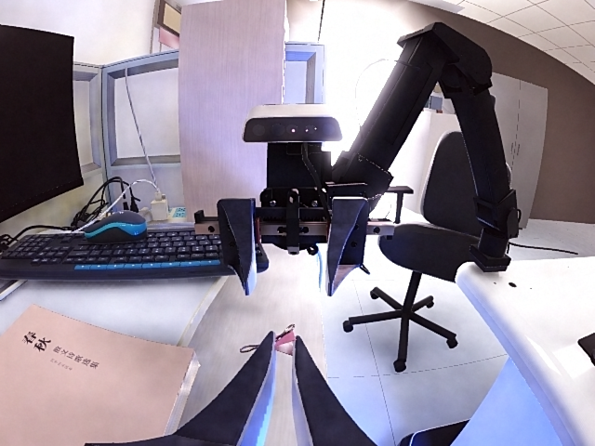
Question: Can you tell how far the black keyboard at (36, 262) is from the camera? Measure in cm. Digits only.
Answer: 25.1

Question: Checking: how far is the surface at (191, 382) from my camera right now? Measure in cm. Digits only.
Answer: 17.9

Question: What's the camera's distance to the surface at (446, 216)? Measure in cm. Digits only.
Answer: 90.6

